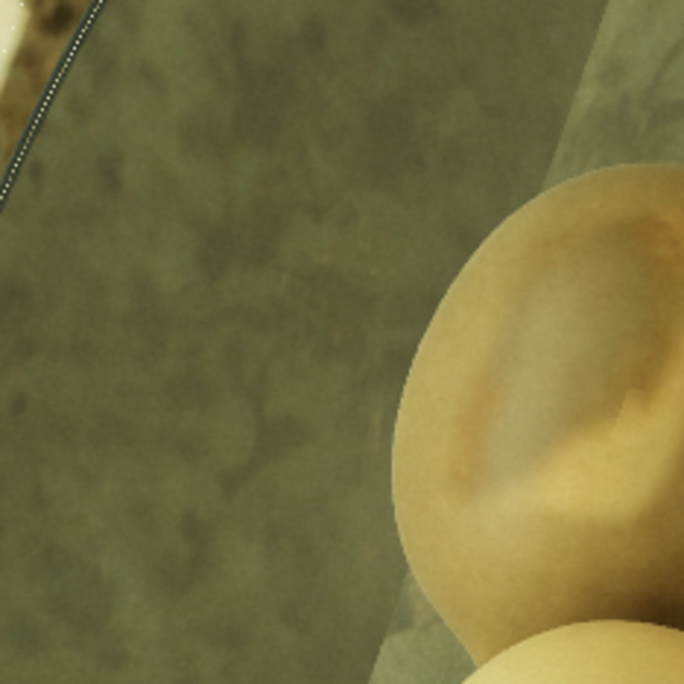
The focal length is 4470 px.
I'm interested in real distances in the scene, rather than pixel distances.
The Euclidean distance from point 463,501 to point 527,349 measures 0.02 meters.
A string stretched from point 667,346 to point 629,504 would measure 0.02 meters.
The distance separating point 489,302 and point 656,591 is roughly 0.04 meters.
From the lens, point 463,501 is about 0.57 meters away.
